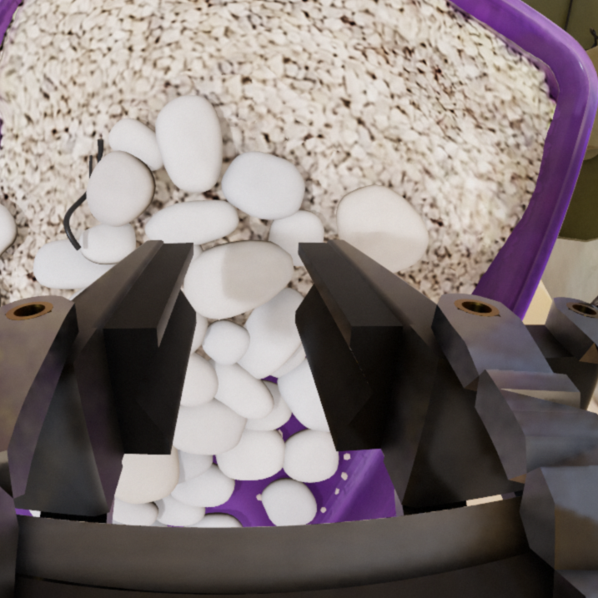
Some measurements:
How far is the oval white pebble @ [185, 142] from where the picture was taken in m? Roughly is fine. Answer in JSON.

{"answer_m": 0.13}

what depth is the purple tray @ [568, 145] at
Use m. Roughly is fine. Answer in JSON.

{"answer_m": 0.12}

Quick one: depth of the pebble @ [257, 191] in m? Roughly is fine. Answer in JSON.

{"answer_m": 0.14}

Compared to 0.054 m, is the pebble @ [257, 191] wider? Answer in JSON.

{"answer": false}

